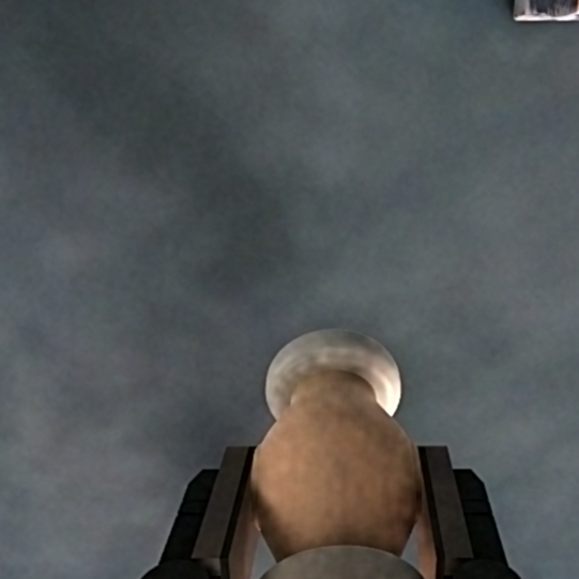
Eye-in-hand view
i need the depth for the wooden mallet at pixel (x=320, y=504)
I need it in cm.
Approximately 12.8 cm.
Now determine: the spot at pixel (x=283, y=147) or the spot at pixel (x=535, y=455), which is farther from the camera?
The farther one is the spot at pixel (x=535, y=455).
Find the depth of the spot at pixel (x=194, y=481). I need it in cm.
Depth: 14.8 cm.
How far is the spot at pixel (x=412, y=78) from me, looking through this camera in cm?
17.2 cm or so.
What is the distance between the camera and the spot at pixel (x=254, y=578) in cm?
Roughly 23.5 cm.
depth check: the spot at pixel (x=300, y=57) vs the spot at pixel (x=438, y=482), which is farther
The spot at pixel (x=300, y=57) is the more distant one.
